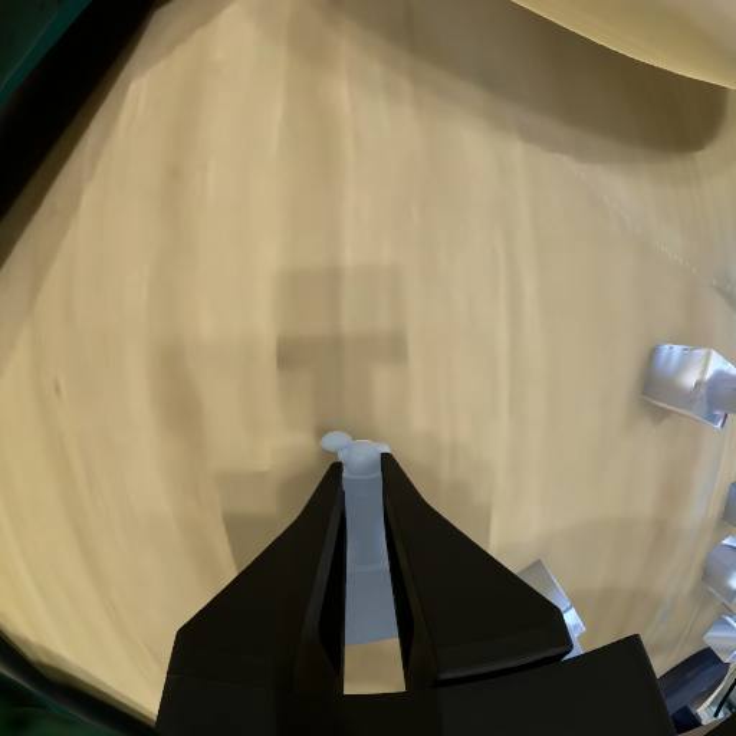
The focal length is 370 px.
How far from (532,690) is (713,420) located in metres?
0.125

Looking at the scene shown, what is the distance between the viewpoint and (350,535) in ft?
0.357

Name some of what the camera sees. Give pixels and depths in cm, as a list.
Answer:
- silvery-white block (713, 380): 9.2 cm

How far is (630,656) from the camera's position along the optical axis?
0.103 ft

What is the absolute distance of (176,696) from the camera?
0.031 m

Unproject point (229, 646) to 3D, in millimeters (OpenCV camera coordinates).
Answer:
(-19, 39, 39)

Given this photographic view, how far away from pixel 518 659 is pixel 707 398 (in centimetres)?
12.1

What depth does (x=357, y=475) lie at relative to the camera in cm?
10.8

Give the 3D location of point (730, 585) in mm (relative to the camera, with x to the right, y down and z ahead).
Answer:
(205, 123, 112)

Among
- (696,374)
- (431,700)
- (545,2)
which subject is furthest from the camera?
(696,374)

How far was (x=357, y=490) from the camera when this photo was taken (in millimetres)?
105

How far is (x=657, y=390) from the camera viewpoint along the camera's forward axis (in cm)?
11.7

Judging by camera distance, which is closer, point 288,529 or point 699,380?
point 288,529

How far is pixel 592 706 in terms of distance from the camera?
2.7 centimetres

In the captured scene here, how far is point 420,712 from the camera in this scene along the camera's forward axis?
3.2 cm

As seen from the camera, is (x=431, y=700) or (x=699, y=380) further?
(x=699, y=380)

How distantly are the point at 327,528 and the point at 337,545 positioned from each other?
0.030m

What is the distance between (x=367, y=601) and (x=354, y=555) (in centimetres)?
1.6
